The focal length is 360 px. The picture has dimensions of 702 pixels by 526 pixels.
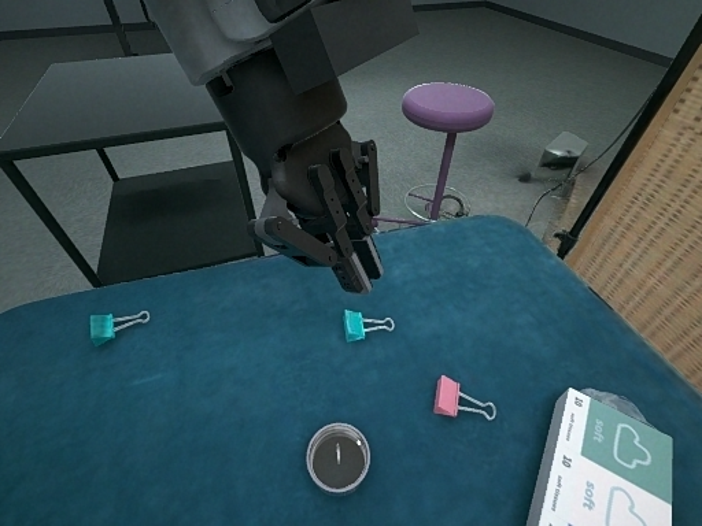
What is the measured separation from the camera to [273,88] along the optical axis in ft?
0.61

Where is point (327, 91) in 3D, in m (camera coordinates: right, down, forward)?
(-0.014, -0.097, 0.202)

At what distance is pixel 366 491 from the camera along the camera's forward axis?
0.940ft

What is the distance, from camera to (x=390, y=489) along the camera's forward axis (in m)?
0.29

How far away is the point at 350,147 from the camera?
10.23 inches

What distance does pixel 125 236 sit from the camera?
1.01 metres

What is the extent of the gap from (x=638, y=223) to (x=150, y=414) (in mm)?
989

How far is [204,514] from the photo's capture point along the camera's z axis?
275 millimetres

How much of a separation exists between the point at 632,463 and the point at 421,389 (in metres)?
0.17

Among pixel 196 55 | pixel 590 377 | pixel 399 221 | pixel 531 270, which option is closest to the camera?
pixel 196 55

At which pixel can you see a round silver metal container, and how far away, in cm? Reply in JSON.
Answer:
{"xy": [347, 451], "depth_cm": 30.1}

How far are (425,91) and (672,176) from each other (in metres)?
0.75

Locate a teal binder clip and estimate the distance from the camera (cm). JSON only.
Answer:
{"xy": [353, 329], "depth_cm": 38.1}

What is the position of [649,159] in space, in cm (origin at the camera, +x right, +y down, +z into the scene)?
(62.5, -21.7, 74.9)

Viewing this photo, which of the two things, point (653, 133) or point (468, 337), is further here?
point (653, 133)

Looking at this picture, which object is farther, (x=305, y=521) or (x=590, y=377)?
(x=590, y=377)

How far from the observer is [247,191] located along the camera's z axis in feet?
2.77

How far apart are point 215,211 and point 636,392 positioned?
1060 millimetres

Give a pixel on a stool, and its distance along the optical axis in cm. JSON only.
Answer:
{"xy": [476, 108], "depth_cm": 110.4}

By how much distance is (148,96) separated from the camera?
0.81 metres

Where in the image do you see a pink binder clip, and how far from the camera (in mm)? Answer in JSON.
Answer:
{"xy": [447, 399], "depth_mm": 329}
